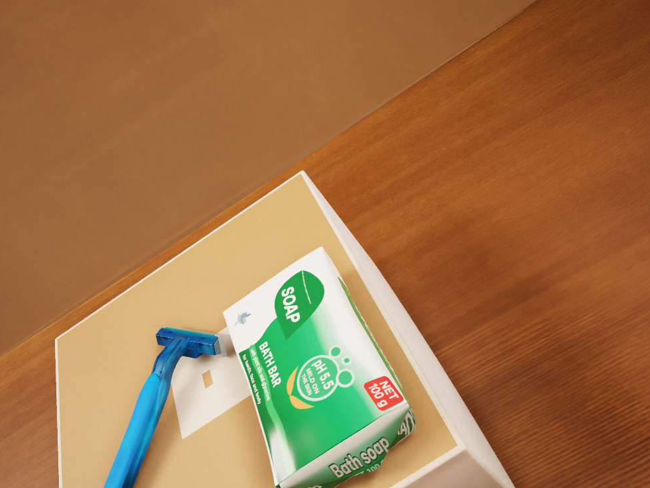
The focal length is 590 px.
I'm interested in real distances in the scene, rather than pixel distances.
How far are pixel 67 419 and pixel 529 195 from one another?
30.5cm

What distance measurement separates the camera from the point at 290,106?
1.562 ft

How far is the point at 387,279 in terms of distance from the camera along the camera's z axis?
0.397 meters

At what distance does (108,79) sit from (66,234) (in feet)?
0.467

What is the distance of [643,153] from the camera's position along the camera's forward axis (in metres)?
0.362

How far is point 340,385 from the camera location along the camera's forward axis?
0.211 m

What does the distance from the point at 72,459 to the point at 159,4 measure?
286mm

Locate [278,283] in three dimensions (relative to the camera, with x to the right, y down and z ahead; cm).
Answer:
(-2.0, 1.7, 25.7)

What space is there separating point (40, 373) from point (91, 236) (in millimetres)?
128

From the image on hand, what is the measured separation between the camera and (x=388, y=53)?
475 millimetres

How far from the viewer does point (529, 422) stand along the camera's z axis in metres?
0.304

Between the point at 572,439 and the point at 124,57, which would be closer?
the point at 572,439

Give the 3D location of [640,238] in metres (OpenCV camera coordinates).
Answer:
(0.179, -0.003, 0.332)

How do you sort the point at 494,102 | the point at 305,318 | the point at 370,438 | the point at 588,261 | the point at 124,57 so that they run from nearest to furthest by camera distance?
1. the point at 370,438
2. the point at 305,318
3. the point at 588,261
4. the point at 124,57
5. the point at 494,102

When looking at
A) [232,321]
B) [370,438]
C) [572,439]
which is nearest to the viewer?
[370,438]

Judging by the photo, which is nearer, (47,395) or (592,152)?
(592,152)

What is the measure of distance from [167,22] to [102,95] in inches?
2.78

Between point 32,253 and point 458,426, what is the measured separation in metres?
0.397

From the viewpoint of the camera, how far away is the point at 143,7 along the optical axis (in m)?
0.392

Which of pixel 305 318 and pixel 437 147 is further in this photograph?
pixel 437 147

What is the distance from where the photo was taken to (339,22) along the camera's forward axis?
44.4 cm

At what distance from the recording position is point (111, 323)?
13.28 inches

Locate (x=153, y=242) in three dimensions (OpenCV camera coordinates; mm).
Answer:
(-151, -1, 519)
